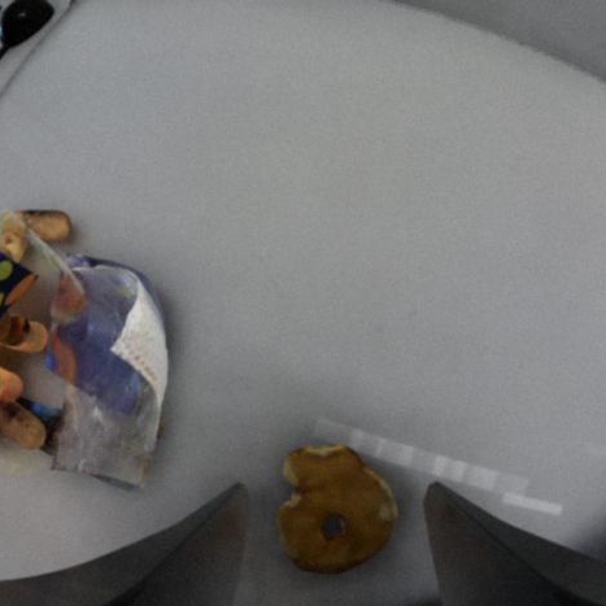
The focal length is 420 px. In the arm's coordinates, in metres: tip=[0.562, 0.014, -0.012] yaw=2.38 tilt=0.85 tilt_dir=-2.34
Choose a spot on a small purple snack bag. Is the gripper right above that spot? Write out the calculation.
Small purple snack bag: pixel (110, 376)
Spot straight below the gripper: (336, 488)
Gap right in the image: about -0.077 m
Gap up in the image: about 0.033 m
Image right, in the arm's axes = (cos(yaw), sin(yaw)) = (cos(2.38), sin(2.38)) = (-0.724, 0.690)
Image up, in the arm's axes = (-sin(yaw), cos(yaw)) = (-0.690, -0.724)
Move = gap right * image right + gap up * image up = -0.077 * (-0.724, 0.690) + 0.033 * (-0.690, -0.724) = (0.033, -0.077) m
Goal = tip + move = (0.562, 0.014) + (0.033, -0.077) = (0.595, -0.063) m
Length of the move = sqrt(0.033^2 + (-0.077)^2) = 0.084 m
Lined up (within 0.02 m)? 0.084 >= 0.02, so no
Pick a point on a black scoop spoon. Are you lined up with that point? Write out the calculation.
Black scoop spoon: pixel (18, 25)
Spot straight below the gripper: (336, 488)
Gap right in the image: about -0.202 m
Gap up in the image: about 0.244 m
Image right, in the arm's axes = (cos(yaw), sin(yaw)) = (cos(2.38), sin(2.38)) = (-0.724, 0.690)
Image up, in the arm's axes = (-sin(yaw), cos(yaw)) = (-0.690, -0.724)
Move = gap right * image right + gap up * image up = -0.202 * (-0.724, 0.690) + 0.244 * (-0.690, -0.724) = (-0.022, -0.316) m
Goal = tip + move = (0.562, 0.014) + (-0.022, -0.316) = (0.540, -0.302) m
Length of the move = sqrt((-0.022)^2 + (-0.316)^2) = 0.317 m
Lined up (within 0.02 m)? 0.317 >= 0.02, so no
